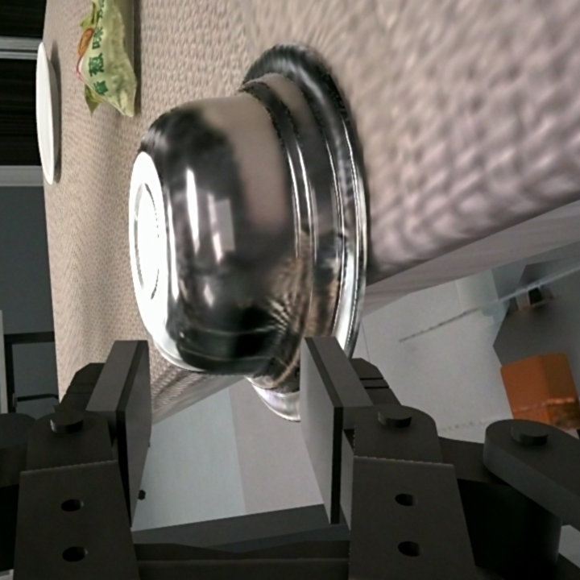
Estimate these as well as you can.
The gap between the jaw tips and the point at (269, 238) is about 7 centimeters.
The gap between the jaw tips and the point at (321, 188) is about 8 centimeters.
The gap between the jaw tips and the point at (258, 152) is about 9 centimeters.
